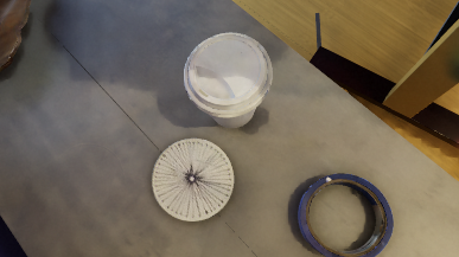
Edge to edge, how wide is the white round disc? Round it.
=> 0.10m
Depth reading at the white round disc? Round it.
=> 0.42m
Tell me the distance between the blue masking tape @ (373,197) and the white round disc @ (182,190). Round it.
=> 0.22m
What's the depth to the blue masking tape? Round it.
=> 0.36m
